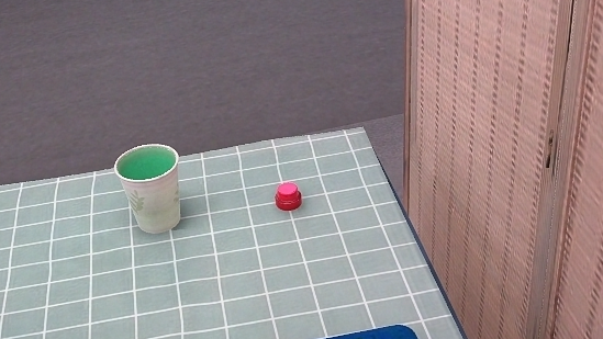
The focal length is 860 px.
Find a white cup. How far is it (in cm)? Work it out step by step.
Position in the image: (151, 177)
Endpoints: (146, 144), (148, 232)
Apparent span = √((148 - 146)² + (232 - 144)²) = 88 px
Actual span ≈ 10.2 cm
Distance from the camera = focal length × actual span / apparent span = 860 × 10.2 / 88 = 99.7 cm
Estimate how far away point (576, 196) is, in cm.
68.5
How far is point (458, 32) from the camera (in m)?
0.96
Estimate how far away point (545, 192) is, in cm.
74.0
